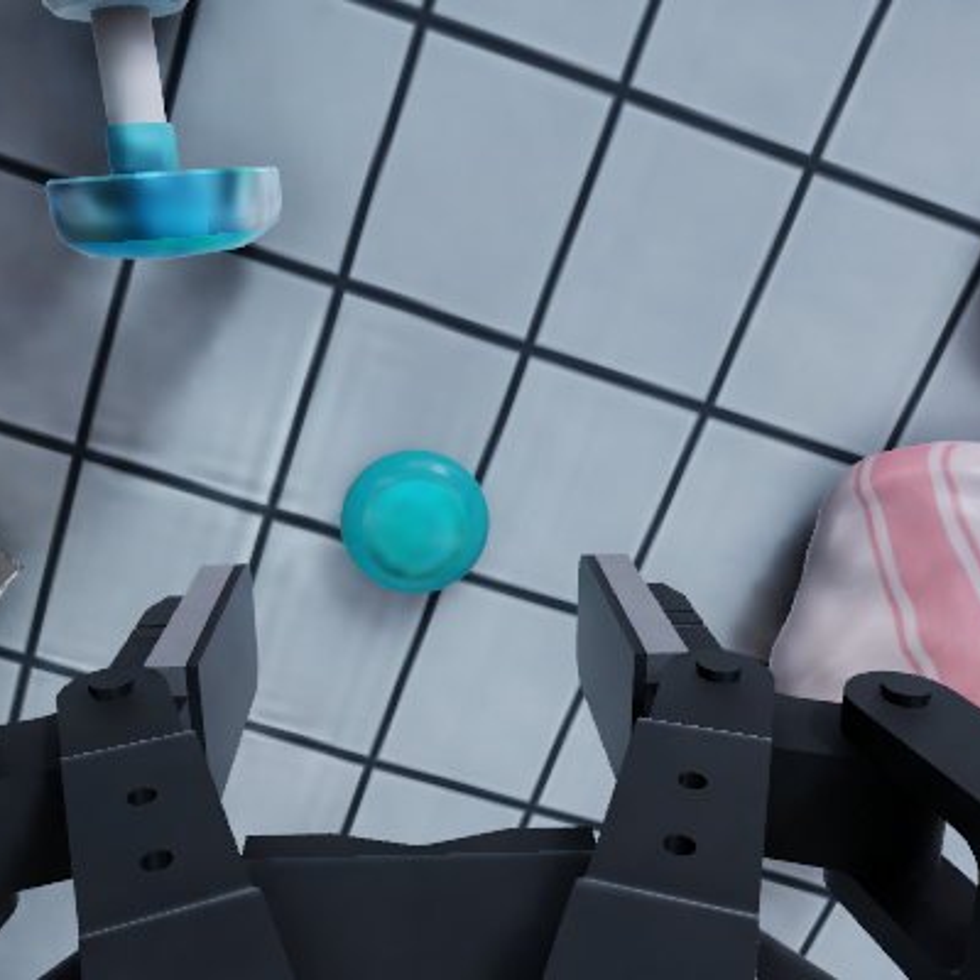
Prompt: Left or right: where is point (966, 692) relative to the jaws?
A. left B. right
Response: B.

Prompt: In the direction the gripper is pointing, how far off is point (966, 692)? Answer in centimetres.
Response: 1.7cm

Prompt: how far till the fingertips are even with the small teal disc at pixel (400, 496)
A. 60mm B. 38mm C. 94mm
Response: B.

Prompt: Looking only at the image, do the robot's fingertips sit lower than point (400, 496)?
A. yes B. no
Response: A.

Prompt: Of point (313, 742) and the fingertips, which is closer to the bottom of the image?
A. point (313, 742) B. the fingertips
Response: A.

